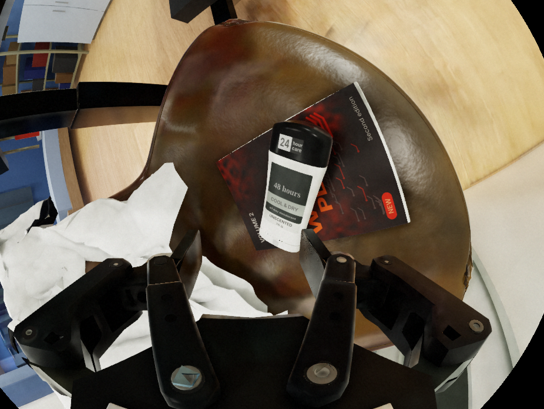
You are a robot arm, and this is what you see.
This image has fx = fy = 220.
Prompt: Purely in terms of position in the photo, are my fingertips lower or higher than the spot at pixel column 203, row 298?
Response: Higher.

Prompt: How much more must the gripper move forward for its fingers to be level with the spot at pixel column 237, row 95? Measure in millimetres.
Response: ~158 millimetres.

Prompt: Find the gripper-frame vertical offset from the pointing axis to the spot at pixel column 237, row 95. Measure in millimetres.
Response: 124 millimetres up.

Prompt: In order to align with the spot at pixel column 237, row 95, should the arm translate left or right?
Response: Left.

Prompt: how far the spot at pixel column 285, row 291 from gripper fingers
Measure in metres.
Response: ~0.231 metres.

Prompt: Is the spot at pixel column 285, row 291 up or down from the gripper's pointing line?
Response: Down.

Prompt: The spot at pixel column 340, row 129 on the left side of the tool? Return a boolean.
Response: False

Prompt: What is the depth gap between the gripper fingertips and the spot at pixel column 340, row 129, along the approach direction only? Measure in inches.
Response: ~3.1 inches.

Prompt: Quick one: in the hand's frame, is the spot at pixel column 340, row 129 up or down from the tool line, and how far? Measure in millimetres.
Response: 76 millimetres up.

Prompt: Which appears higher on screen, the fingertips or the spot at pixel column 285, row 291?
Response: The fingertips.

